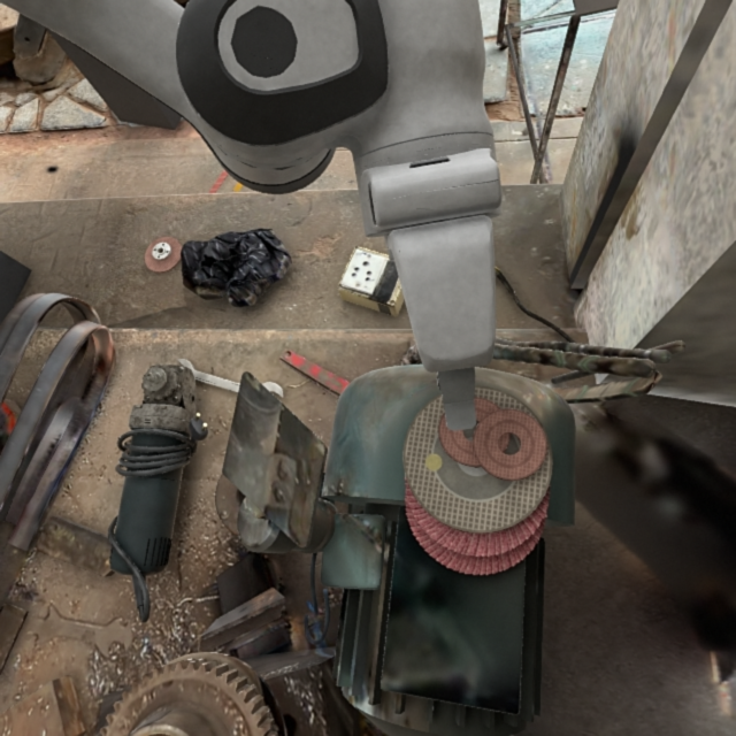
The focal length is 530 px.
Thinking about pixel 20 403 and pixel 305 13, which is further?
pixel 20 403

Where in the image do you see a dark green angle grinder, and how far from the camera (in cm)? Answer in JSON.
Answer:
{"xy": [136, 531], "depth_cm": 60.6}

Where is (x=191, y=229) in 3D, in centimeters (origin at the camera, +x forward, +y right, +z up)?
(86.5, -28.7, 22.5)

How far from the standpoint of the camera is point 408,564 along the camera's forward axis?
0.394 m

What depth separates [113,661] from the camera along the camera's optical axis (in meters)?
0.633

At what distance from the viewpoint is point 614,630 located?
1.849 feet

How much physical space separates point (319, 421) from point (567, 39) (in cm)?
54.8

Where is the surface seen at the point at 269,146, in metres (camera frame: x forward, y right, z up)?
(0.291, -0.054, 0.121)

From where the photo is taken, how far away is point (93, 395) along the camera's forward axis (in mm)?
740

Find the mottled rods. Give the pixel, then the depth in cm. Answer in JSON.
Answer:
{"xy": [596, 363], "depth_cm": 41.4}

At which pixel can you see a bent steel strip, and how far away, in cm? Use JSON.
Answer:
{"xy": [44, 455], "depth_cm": 71.9}

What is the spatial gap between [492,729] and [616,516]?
29.1 cm

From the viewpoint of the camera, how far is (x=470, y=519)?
0.367m

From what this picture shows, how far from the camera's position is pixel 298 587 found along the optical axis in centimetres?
62.6

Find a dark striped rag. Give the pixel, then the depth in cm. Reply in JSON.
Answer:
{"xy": [261, 257], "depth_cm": 76.7}

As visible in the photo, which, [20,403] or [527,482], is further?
[20,403]

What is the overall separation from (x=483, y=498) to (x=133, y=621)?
0.503m

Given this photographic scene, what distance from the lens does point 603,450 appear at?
620 millimetres

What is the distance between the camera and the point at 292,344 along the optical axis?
0.722 meters

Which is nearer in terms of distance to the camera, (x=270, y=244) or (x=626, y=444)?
(x=626, y=444)

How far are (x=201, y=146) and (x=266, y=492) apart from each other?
0.925m
